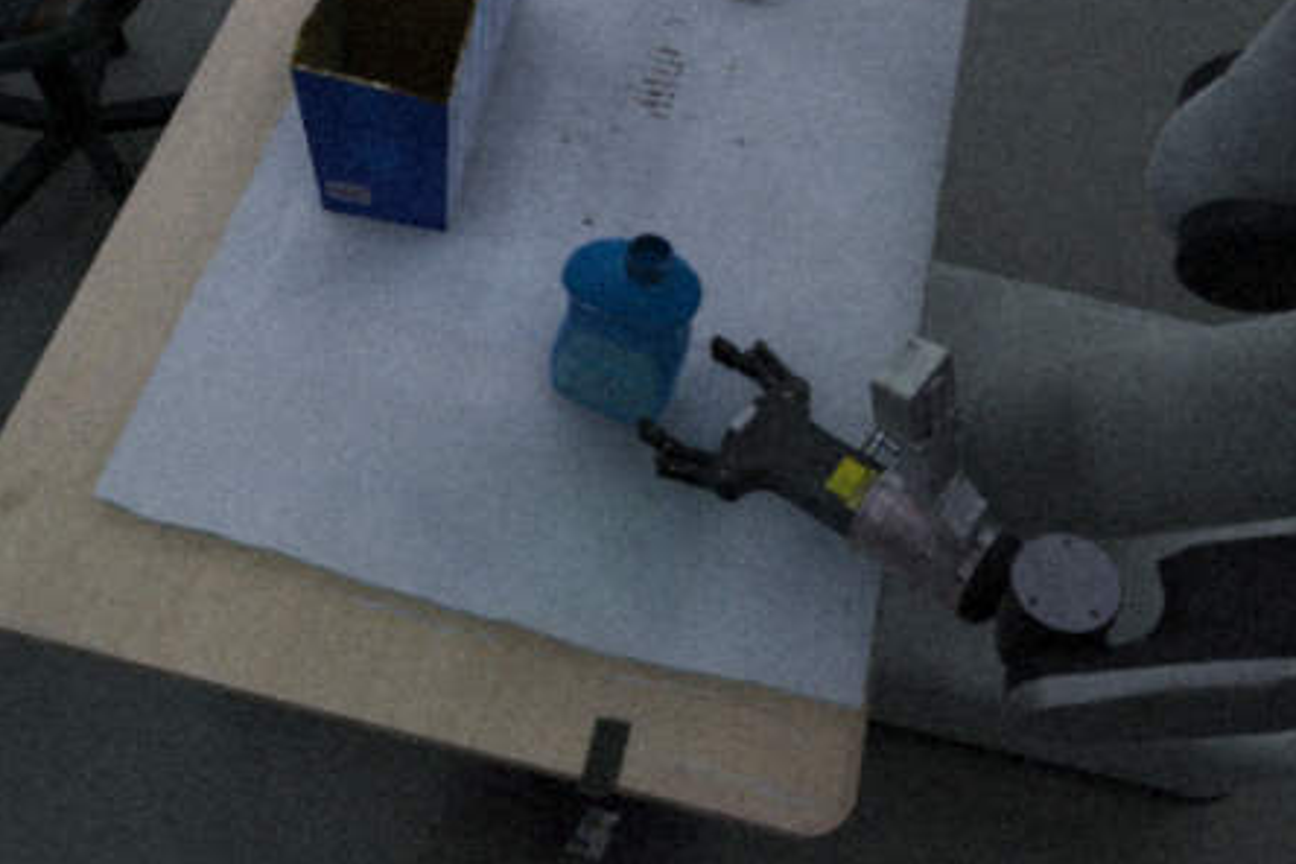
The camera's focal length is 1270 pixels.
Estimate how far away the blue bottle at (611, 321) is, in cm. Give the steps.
Physical span ~ 7.9 cm
Opposite edges: (563, 309), (688, 341)
Span in the image = sqrt((688 - 563)**2 + (341 - 309)**2) = 129 px
Depth = focal length * physical span / span in the image = 1270 * 7.9 / 129 = 77.8 cm
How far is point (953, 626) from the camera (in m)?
1.21
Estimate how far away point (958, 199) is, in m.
1.82
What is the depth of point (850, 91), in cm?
104.3
